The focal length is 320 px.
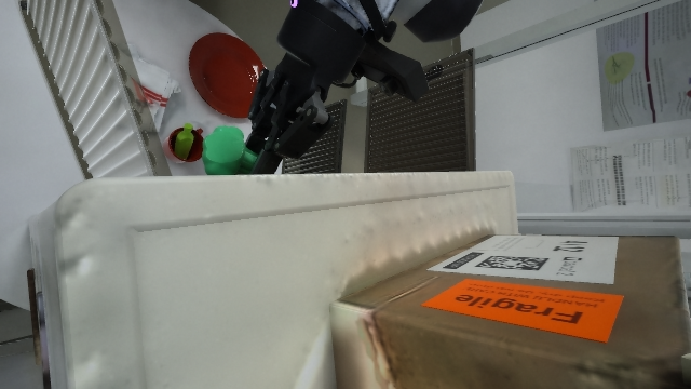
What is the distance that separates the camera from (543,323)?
138 millimetres

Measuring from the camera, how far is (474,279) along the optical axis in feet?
0.700

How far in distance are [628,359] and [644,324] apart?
1.28 inches

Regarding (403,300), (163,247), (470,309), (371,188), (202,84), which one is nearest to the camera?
(163,247)

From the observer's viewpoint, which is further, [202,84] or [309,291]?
[202,84]

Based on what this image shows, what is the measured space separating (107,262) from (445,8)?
14.48 inches

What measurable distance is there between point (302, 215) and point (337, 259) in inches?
1.54

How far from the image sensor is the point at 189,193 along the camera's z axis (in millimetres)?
142

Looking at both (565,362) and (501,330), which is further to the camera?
(501,330)

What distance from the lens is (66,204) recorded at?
0.113m

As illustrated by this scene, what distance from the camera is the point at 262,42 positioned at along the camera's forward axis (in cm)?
197.8

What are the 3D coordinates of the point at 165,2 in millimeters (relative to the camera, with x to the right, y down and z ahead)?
(-509, -543, 914)

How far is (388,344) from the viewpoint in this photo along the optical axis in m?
0.166

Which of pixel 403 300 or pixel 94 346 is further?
pixel 403 300

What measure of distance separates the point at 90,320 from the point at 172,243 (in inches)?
1.46

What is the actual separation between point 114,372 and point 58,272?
0.137ft

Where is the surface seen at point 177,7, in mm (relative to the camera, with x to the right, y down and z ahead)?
(-487, -543, 936)

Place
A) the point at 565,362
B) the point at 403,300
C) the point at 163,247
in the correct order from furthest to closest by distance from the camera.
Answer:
the point at 403,300
the point at 163,247
the point at 565,362

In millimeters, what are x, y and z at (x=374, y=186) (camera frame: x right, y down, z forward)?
(20, -6, 231)

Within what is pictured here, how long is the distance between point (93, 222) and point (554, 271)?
0.247m

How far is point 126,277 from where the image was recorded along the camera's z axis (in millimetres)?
124

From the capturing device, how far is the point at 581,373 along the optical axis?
0.356 feet

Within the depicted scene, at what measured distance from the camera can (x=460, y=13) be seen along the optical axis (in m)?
0.343
